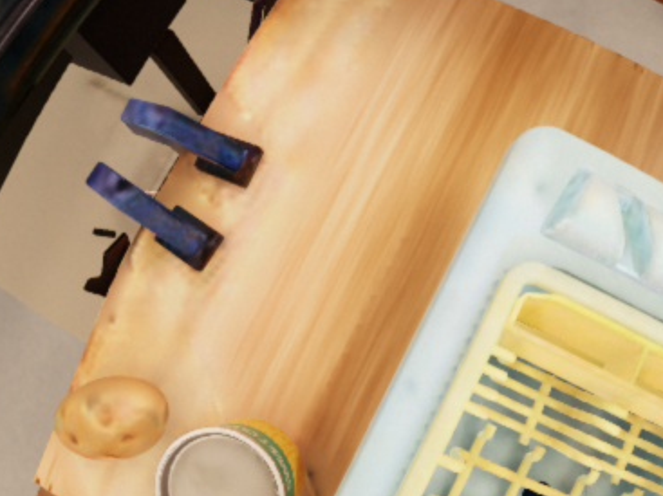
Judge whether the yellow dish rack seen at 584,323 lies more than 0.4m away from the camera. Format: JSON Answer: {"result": false}
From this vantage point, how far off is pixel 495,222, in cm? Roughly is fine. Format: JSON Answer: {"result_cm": 22}
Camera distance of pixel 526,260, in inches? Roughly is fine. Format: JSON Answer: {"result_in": 9}
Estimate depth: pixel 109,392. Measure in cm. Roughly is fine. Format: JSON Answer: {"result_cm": 28}
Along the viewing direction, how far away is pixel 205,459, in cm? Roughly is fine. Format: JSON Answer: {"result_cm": 25}
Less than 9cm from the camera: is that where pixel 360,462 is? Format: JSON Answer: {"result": false}
